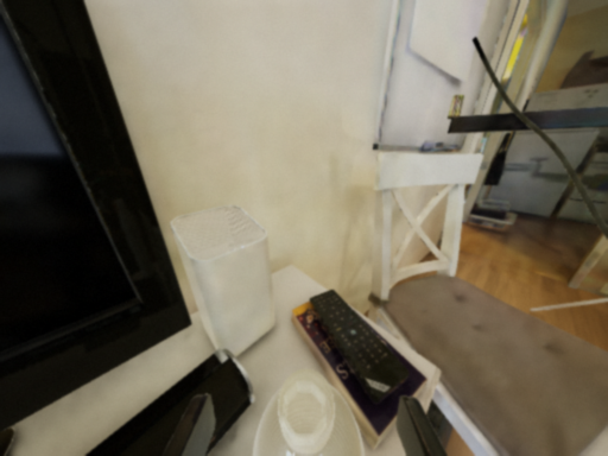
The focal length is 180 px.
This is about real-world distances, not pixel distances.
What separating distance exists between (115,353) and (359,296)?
37.63 inches

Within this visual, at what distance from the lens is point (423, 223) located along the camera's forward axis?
1.360 meters

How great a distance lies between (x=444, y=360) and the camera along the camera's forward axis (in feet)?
1.381

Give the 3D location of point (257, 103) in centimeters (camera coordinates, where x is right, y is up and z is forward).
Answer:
(-9.3, 24.6, 35.6)

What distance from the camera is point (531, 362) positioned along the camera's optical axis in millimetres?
412

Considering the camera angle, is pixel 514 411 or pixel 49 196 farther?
pixel 514 411

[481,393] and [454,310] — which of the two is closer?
[481,393]

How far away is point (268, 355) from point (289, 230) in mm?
298

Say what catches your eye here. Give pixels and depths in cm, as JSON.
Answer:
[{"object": "white router", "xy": [223, 248], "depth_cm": 22.5}, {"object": "white chair", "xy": [462, 171], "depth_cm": 60.9}, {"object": "black remote control", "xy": [378, 380], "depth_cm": 20.9}]

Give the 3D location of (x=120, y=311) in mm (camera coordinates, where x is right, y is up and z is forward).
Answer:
(-221, -101, 216)

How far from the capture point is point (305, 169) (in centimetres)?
48.3

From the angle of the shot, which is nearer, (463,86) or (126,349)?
(126,349)

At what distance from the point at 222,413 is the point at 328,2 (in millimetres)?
718

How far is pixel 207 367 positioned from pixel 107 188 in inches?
8.44

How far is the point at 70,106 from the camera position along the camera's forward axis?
148 mm

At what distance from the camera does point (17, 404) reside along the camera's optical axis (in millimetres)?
179

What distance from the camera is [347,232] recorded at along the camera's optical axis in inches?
27.97

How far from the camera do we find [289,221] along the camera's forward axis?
0.501 m
